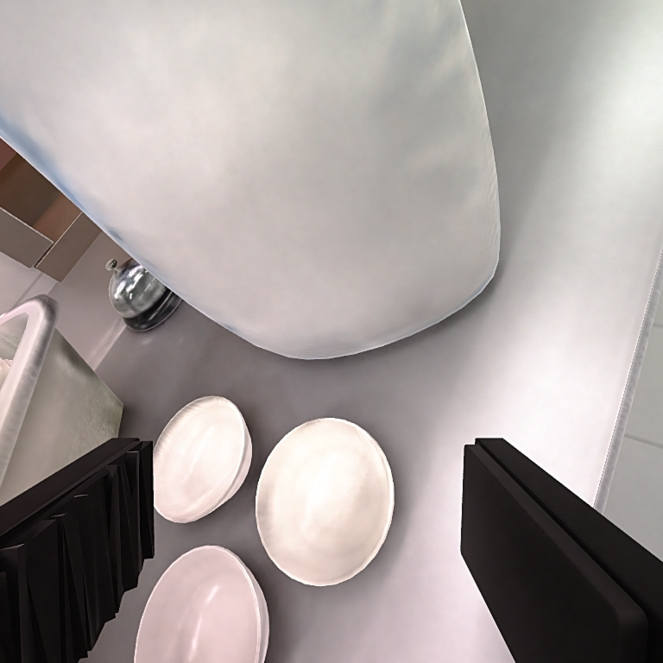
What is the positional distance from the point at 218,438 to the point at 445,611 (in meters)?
0.162

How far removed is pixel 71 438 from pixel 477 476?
28.0 cm

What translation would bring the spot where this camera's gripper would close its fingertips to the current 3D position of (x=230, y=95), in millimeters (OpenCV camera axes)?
(-23, -105, 17)

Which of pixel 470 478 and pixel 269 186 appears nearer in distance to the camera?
pixel 470 478

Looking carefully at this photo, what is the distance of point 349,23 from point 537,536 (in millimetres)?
127

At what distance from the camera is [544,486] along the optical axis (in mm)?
62

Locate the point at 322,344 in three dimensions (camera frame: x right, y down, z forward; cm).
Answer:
(-0.5, 0.8, 21.2)

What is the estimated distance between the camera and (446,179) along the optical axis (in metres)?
0.147

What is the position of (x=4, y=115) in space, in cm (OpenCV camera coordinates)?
(-11.6, -7.7, 12.9)

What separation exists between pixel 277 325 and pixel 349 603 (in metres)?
0.141

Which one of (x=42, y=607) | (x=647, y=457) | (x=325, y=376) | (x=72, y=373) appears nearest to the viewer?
(x=42, y=607)

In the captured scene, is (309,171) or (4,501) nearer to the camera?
(309,171)

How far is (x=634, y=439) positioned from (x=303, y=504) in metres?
0.960

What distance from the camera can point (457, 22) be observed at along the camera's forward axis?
0.416 feet

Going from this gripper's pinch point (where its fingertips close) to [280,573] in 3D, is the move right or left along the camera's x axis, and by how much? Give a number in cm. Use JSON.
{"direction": "left", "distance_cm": 2.2}

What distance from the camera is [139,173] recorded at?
0.126m

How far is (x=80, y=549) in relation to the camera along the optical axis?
0.201 ft

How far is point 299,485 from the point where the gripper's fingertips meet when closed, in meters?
0.127

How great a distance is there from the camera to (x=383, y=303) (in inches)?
7.15

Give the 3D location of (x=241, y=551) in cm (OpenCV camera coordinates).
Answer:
(-5.2, 12.7, 21.0)

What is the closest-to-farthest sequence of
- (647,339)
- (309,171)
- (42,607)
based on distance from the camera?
(42,607), (309,171), (647,339)

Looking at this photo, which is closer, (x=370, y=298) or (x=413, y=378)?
(x=370, y=298)

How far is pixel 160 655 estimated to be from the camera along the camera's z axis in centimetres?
18.1

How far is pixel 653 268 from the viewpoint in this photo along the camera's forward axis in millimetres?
187

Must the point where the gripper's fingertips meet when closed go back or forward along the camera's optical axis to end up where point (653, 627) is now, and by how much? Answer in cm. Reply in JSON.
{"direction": "back", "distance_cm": 4.7}

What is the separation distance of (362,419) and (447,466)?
55 mm

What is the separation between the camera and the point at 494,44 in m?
0.339
